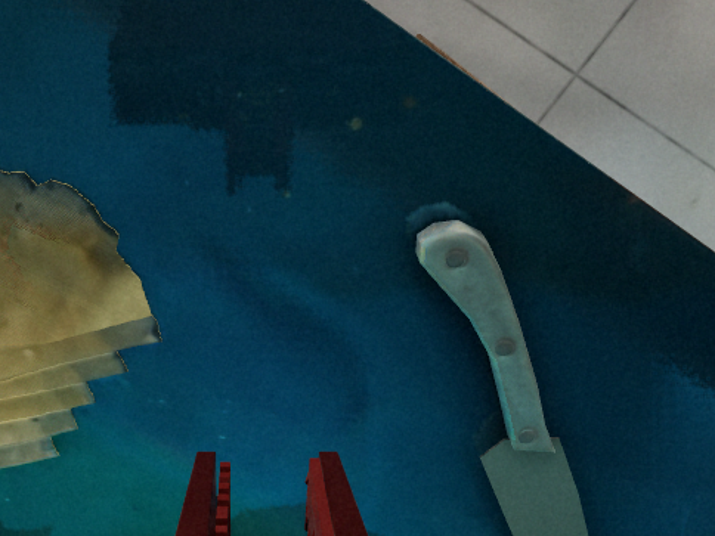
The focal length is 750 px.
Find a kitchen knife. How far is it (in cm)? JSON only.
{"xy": [550, 501], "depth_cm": 27.6}
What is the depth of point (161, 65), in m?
0.22
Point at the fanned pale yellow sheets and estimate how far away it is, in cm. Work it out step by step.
Pixel: (27, 251)
Endpoints: (14, 171), (68, 337)
Size in the image = sqrt((68 - 14)^2 + (337 - 171)^2) = 175 px
Actual size: about 6.0 cm
Distance from the camera = focal length * actual size / size in the image = 750 * 6.0 / 175 = 25.7 cm
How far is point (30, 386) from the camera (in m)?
0.26
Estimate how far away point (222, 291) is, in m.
0.25
